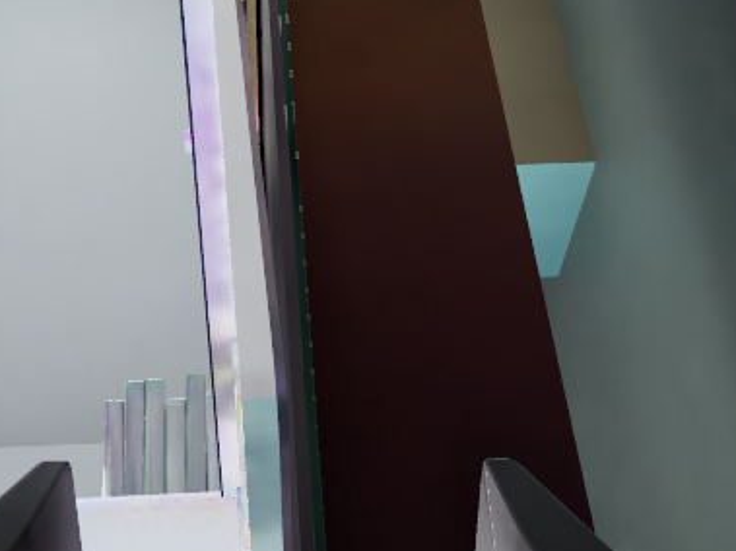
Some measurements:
Based on this wrist cam shot, is the spot at pixel x=422, y=193 left of where the TCP is now? Return a boolean.

false

What's the distance from the claw tips to the spot at pixel x=492, y=74? Tell me briefly.

Around 8.8 centimeters, I'd say.

Work out how far the spot at pixel x=422, y=193 is from the camera's viewpoint. Tell me briefly.

About 16.5 centimeters.

What's the vertical misalignment between the gripper heading and the spot at pixel x=422, y=193, seen in the wrist cam? Answer in a sentence.

I'd say 0.4 centimeters up.

